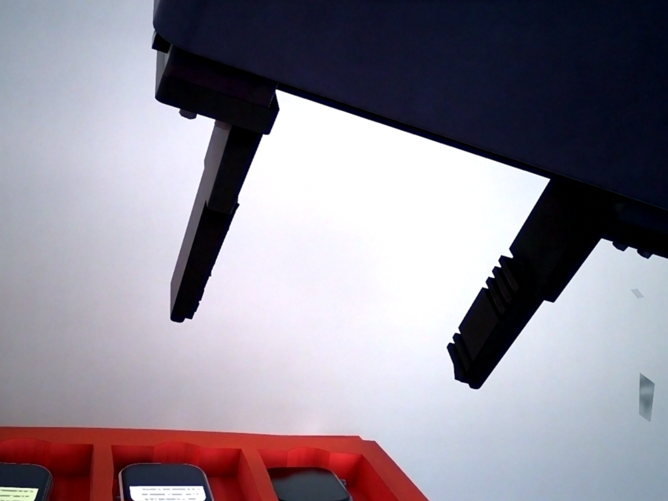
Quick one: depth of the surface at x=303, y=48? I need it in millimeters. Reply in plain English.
The surface at x=303, y=48 is at a depth of 179 mm.
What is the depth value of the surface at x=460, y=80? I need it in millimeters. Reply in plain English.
The z-distance from the camera to the surface at x=460, y=80 is 188 mm.
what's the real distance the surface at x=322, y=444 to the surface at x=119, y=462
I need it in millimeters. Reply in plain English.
Measured point to point, the surface at x=322, y=444 and the surface at x=119, y=462 are 109 mm apart.
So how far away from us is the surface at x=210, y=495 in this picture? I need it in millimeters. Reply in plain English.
The distance between the lens and the surface at x=210, y=495 is 402 mm.
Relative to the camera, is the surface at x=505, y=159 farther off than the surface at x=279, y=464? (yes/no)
no
